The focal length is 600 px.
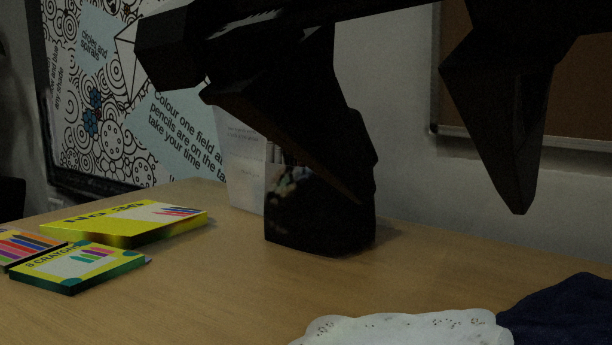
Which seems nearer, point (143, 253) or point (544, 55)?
point (544, 55)

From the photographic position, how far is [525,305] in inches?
31.64

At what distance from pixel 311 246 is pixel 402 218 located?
30.1cm

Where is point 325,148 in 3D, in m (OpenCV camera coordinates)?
(0.008, -0.009, 0.234)

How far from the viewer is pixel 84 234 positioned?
111.3 cm

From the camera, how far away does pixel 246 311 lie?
0.834 metres

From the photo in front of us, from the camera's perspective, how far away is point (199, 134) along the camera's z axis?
1.641m

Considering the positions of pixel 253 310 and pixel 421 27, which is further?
pixel 421 27

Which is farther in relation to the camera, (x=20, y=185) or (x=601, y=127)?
(x=20, y=185)

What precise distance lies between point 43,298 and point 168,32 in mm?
789

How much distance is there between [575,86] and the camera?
38.46 inches

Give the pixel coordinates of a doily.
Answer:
(473, 313)

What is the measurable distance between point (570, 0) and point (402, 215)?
115.9 cm

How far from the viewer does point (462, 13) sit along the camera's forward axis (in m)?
1.080

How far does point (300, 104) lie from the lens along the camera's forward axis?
0.748 ft

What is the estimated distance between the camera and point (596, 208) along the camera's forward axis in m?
1.007

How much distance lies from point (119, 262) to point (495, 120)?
2.959 ft

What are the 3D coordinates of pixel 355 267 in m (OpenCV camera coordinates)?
(0.080, 0.154, 0.981)
